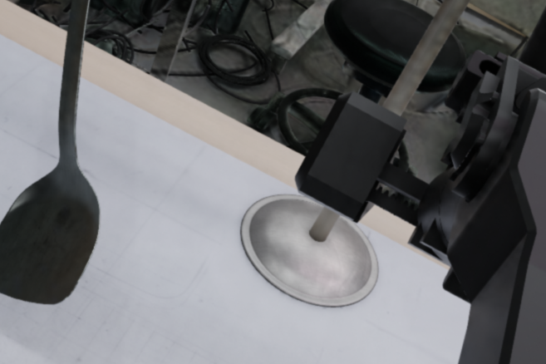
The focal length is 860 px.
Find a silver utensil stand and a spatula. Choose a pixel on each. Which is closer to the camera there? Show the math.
Silver utensil stand: at (318, 255), depth ≈ 84.7 cm
Spatula: at (66, 210), depth ≈ 63.8 cm
Compare the depths: 63.8 < 84.7
Closer: spatula
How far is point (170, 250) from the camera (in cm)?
80.5
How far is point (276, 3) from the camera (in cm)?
260.1
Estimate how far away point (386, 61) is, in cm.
169.1
